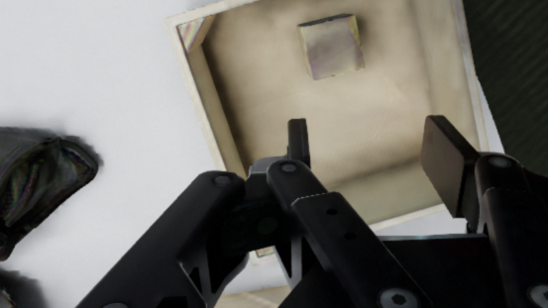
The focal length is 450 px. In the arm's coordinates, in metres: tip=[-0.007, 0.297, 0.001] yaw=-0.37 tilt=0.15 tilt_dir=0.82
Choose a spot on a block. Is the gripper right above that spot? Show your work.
Block: at (337, 37)
Where the gripper would land: (325, 89)
Offset right in the picture: about 0.002 m
Offset up in the picture: about 0.033 m
Picture right, in the arm's axes = (cos(yaw), sin(yaw)) = (cos(-0.37), sin(-0.37)) = (0.932, -0.362)
Picture up, in the arm's axes = (-sin(yaw), cos(yaw)) = (0.362, 0.932)
Move = offset right * picture right + offset up * picture up = 0.002 * (0.932, -0.362) + 0.033 * (0.362, 0.932) = (0.014, 0.030) m
New position = tip + move = (-0.007, 0.297) + (0.014, 0.030) = (0.007, 0.327) m
Distance to move = sqrt(0.014^2 + 0.030^2) = 0.033 m
Lined up (within 0.02 m)? 0.033 >= 0.02, so no
